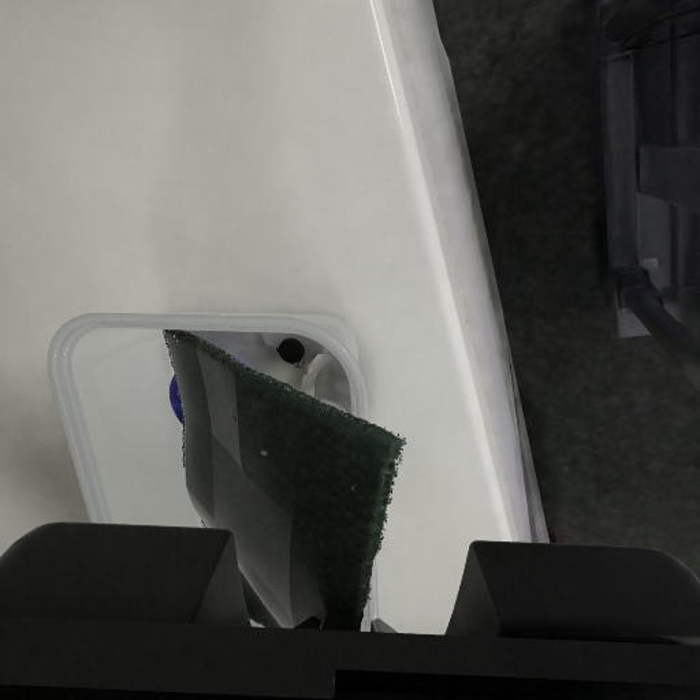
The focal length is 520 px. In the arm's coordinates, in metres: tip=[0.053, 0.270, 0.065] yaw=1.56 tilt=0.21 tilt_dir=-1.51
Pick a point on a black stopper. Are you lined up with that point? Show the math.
Black stopper: pixel (290, 352)
Spot straight below the gripper: (367, 543)
Error right in the picture ≈ -0.043 m
Error up in the picture ≈ 0.050 m
Picture right, in the arm's axes = (cos(yaw), sin(yaw)) = (cos(1.56), sin(1.56)) = (0.011, 1.000)
Picture up, in the arm's axes = (-sin(yaw), cos(yaw)) = (-1.000, 0.011)
Move = error right * picture right + error up * picture up = -0.043 * (0.011, 1.000) + 0.050 * (-1.000, 0.011) = (-0.050, -0.042) m
New position = tip + move = (0.053, 0.270) + (-0.050, -0.042) = (0.003, 0.228) m
Distance to move = sqrt((-0.050)^2 + (-0.042)^2) = 0.065 m
Lined up (within 0.02 m)? 0.065 >= 0.02, so no
